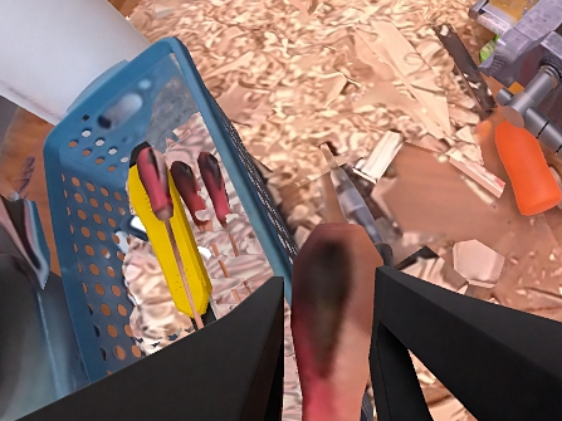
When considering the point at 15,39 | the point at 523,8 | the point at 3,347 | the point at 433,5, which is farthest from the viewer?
the point at 433,5

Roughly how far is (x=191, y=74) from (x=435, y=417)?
265 millimetres

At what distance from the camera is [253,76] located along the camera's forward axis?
352mm

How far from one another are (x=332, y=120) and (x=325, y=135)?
0.050 ft

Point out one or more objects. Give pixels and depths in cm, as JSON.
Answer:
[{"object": "blue plastic basket", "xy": [130, 118], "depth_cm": 28.1}]

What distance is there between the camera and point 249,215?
18.0cm

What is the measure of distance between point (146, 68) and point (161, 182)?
79 mm

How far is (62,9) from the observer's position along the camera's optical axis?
21.2cm

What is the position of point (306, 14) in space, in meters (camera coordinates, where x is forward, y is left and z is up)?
(0.361, -0.024, 0.195)

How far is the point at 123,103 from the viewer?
267mm

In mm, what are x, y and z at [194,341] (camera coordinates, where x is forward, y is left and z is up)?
(43, 10, -15)

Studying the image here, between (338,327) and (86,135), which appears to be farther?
(86,135)

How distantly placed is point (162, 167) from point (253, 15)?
217mm

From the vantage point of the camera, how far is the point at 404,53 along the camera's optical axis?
303 millimetres

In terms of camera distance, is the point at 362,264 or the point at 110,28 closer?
the point at 362,264

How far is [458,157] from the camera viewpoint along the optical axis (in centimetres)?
26.5

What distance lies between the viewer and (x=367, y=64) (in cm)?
31.8

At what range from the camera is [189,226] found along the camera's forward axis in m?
0.26
